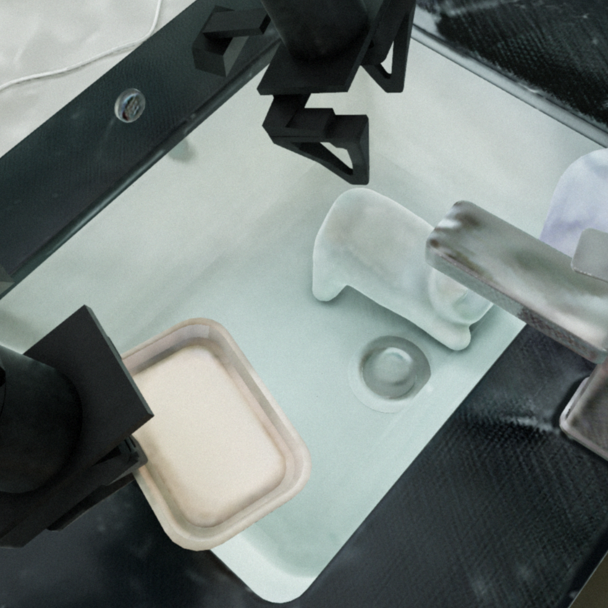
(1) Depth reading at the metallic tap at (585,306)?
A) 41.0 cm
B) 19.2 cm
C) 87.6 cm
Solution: A)
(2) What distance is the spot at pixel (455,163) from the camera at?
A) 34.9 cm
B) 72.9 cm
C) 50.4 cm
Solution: B)
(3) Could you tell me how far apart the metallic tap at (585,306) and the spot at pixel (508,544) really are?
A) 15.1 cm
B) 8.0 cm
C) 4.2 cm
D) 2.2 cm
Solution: A)
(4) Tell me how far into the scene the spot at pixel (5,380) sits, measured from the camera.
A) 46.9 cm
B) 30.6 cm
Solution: B)
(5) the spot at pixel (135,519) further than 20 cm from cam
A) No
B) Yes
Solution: B)
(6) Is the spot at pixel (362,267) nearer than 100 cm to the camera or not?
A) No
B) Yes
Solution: B)
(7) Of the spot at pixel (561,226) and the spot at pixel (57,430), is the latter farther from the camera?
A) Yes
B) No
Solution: B)
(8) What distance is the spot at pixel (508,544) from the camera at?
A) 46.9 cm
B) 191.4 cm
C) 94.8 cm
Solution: A)
